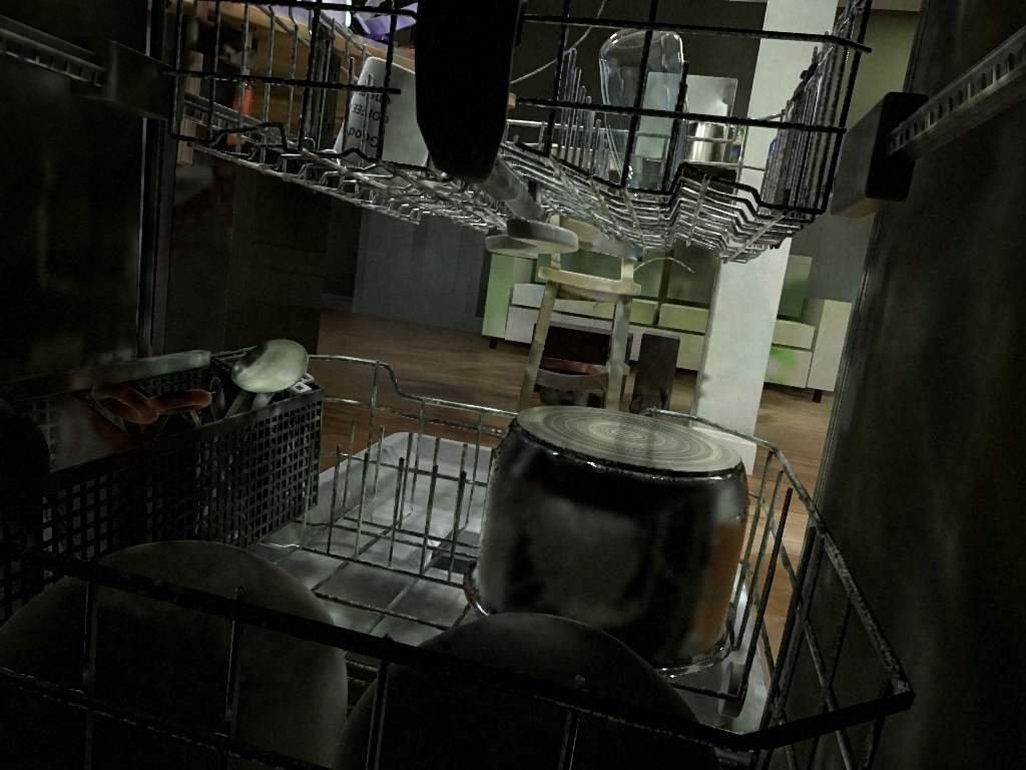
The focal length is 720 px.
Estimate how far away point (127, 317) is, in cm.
59.7
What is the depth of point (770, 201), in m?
0.783
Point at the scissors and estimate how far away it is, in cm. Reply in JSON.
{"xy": [111, 395], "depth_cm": 48.2}
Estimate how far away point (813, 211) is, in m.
0.461
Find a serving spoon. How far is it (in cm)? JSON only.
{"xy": [288, 363], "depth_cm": 63.8}
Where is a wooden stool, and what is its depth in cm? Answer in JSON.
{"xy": [580, 290], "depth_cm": 246.0}
